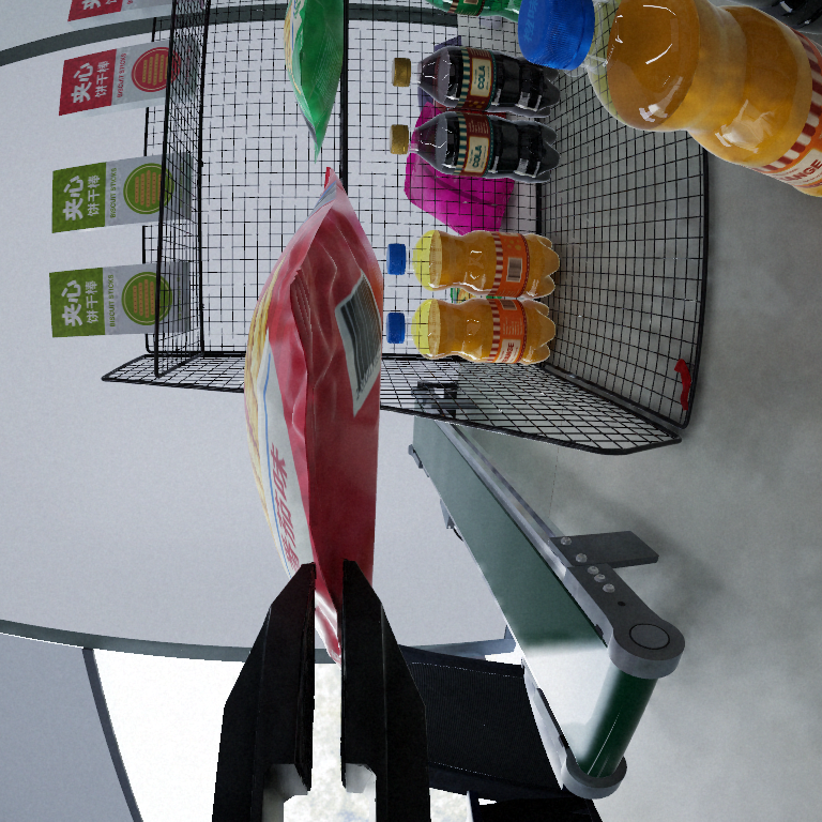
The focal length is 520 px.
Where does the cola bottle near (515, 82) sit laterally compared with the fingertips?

Best guess: 15.3 cm right.

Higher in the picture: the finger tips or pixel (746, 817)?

In the picture, the finger tips appear higher than pixel (746, 817).

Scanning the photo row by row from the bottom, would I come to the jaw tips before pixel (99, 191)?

Yes.

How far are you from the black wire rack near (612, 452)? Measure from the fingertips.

18.7 cm, roughly.

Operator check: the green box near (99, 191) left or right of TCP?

Going by the photo, left.

